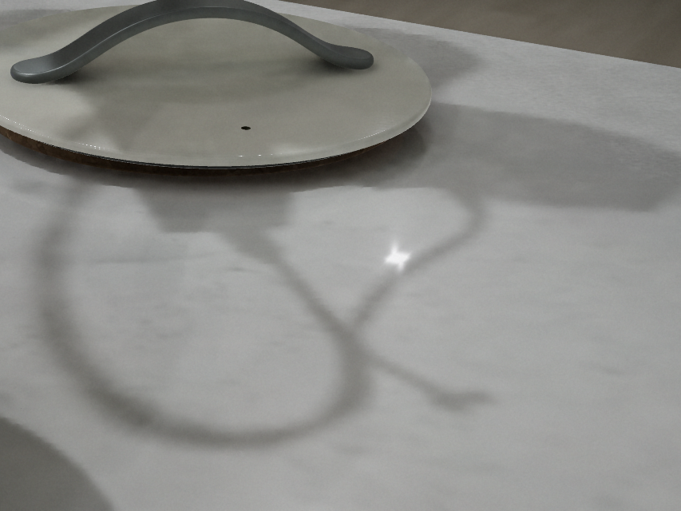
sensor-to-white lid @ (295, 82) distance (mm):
608
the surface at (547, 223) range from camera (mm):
522
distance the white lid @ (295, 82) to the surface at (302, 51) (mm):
44
